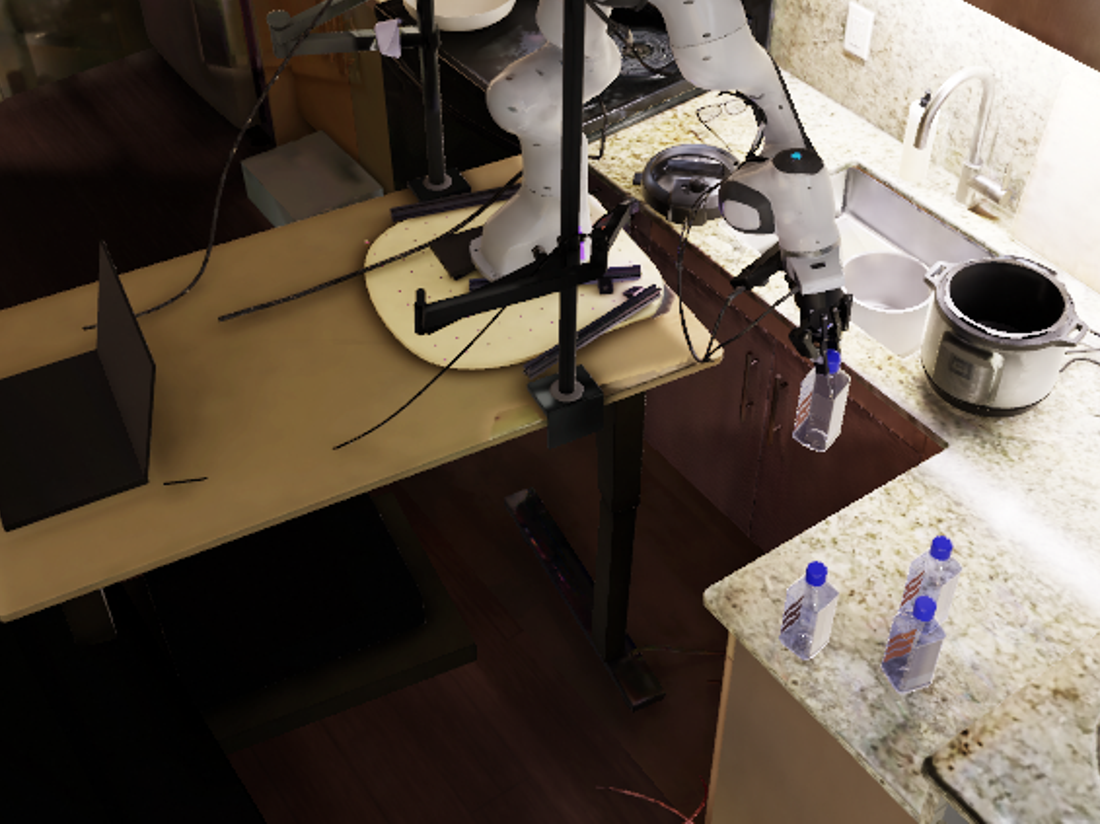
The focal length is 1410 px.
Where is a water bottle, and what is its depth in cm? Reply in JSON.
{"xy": [925, 639], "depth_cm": 202.9}
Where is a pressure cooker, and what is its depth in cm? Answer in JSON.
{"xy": [999, 316], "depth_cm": 261.7}
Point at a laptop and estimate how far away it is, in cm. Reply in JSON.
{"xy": [96, 406], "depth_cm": 226.5}
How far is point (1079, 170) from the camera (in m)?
2.707
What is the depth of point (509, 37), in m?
3.448
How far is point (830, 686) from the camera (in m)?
2.135
